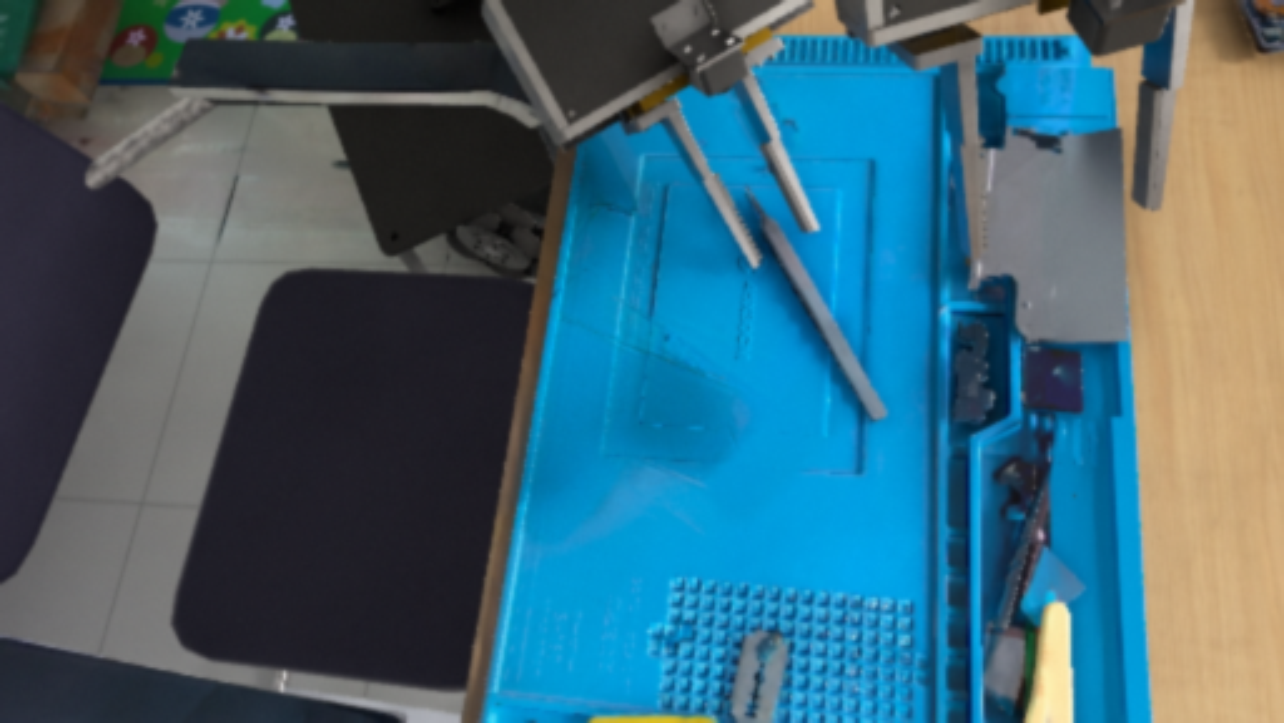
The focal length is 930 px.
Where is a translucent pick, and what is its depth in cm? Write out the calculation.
Pixel: (1052, 573)
Endpoints: (1018, 608), (1063, 563)
Size in the image = sqrt((1063 - 1018)^2 + (608 - 563)^2) = 64 px
Real size ≈ 3.1 cm
Distance = focal length * real size / size in the image = 930 * 3.1 / 64 = 45.0 cm
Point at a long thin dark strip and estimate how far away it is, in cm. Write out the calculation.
Pixel: (1009, 586)
Endpoints: (998, 629), (1038, 489)
Size in the image = sqrt((1038 - 998)^2 + (629 - 489)^2) = 146 px
Real size ≈ 7.1 cm
Distance = focal length * real size / size in the image = 930 * 7.1 / 146 = 45.2 cm
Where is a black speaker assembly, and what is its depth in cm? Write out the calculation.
Pixel: (974, 410)
Endpoints: (973, 321), (973, 424)
Size in the image = 424 - 321 = 103 px
Real size ≈ 5.5 cm
Distance = focal length * real size / size in the image = 930 * 5.5 / 103 = 49.7 cm
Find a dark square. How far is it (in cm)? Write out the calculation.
Pixel: (1062, 387)
Endpoints: (1052, 349), (1052, 411)
Size in the image = 411 - 349 = 62 px
Real size ≈ 3.2 cm
Distance = focal length * real size / size in the image = 930 * 3.2 / 62 = 48.0 cm
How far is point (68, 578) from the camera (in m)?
1.33
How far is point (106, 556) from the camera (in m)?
1.34
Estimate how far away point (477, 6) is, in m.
1.17
